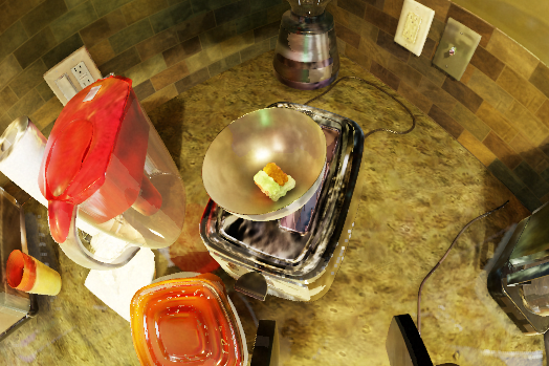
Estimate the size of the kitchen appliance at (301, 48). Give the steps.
True span ≈ 15.2 cm
Opposite edges: (275, 48), (338, 50)
Apparent span = sqrt((338 - 275)^2 + (50 - 48)^2) = 63 px
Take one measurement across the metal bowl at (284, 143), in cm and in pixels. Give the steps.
True span ≈ 12.1 cm
Opposite edges: (238, 216), (292, 109)
Apparent span = sqrt((292 - 238)^2 + (216 - 109)^2) = 120 px
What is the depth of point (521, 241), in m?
0.361
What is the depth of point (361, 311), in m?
0.356
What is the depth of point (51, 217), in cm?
17.1
